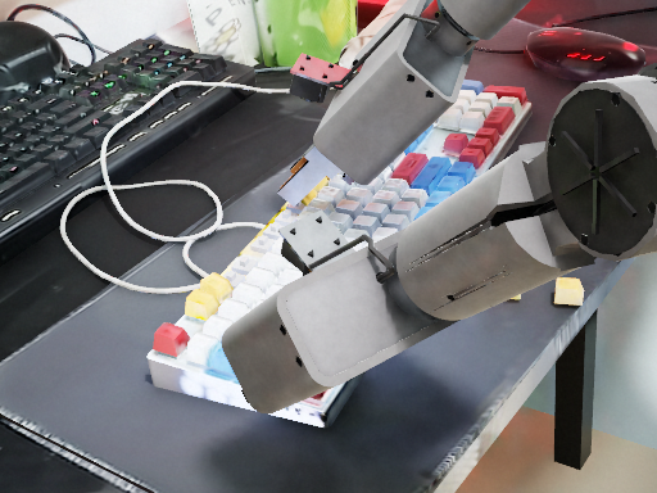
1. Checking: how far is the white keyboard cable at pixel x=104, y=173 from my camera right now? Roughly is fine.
85 centimetres.
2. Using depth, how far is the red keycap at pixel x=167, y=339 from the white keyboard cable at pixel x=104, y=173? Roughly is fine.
26 centimetres.
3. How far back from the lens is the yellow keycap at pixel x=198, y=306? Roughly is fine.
66 centimetres.
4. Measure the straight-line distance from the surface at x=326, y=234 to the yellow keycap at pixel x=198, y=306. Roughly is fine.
15 centimetres.
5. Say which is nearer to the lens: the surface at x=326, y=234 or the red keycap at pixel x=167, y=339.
The surface at x=326, y=234.
